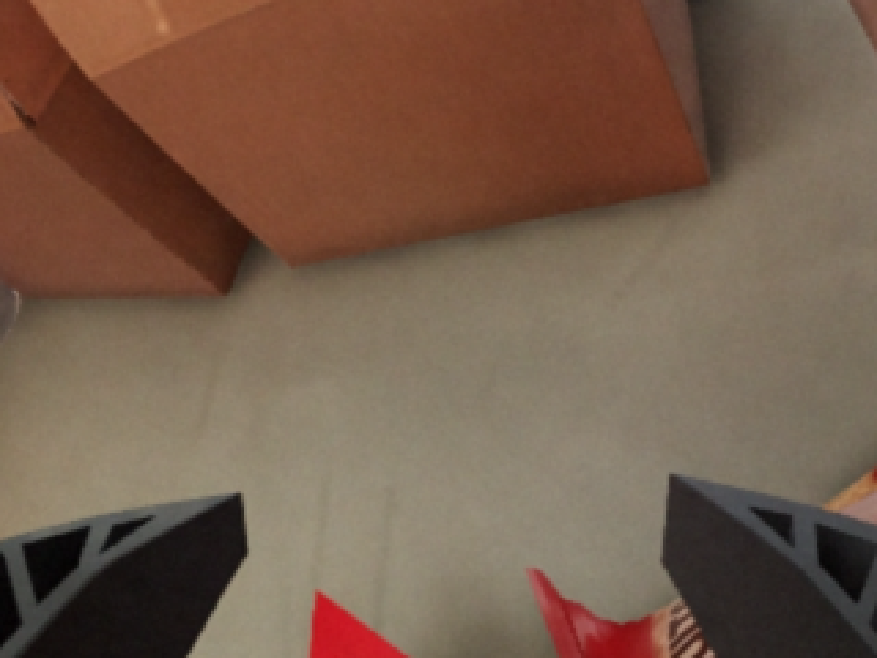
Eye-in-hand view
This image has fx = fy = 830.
**in the cam frame, jaws up or down toward the spot at (311, 187)**
Up.

**Align with the spot at (311, 187): left or right?**
Left.

**Along the gripper's pointing direction, would the spot at (311, 187) lie beyond a 0.1 m advance?**
Yes.

